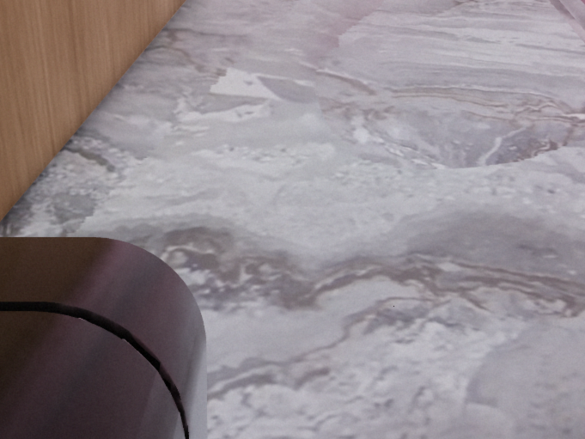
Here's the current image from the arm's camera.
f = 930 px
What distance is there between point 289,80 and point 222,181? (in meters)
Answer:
0.067 meters or so.
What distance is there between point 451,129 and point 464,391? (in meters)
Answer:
0.118 meters or so.
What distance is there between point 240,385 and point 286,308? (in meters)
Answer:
0.030 meters or so.
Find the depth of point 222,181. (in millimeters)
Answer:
298 millimeters, roughly.
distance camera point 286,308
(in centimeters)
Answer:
25.7 centimeters from the camera.
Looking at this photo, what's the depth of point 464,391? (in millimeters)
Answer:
Close to 238 millimeters.
